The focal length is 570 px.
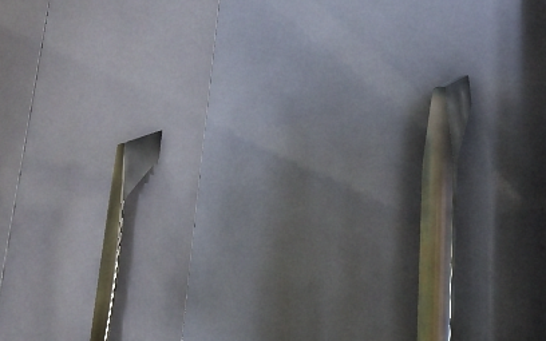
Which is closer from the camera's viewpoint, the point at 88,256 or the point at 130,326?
the point at 130,326

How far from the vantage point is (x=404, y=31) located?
275 millimetres

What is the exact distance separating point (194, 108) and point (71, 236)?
0.130m

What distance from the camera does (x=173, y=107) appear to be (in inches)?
14.39

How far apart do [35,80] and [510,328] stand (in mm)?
408

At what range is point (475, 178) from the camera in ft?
0.771

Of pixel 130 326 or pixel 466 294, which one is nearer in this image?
pixel 466 294

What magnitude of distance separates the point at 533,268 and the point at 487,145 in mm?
55

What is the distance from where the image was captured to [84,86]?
1.417ft

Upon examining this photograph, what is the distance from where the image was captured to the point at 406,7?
27.8 cm

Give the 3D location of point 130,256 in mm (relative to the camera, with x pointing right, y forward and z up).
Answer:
(-87, 357, -53)

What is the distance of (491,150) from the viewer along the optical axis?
0.234 metres

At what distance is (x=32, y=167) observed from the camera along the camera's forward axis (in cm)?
44.9

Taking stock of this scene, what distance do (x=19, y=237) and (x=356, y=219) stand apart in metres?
0.286

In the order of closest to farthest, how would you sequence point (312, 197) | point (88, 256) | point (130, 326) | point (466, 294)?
point (466, 294), point (312, 197), point (130, 326), point (88, 256)

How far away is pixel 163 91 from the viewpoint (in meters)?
0.375

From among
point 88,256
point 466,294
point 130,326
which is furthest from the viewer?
point 88,256

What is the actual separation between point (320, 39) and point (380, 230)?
0.364 ft

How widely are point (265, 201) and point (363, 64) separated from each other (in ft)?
0.280

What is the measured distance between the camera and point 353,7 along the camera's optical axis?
298 millimetres

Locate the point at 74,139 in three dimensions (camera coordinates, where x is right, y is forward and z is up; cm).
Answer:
(-14.1, 42.4, 2.1)

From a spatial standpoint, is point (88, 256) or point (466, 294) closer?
point (466, 294)

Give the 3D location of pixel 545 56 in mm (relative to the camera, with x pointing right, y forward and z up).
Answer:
(111, 230, 46)
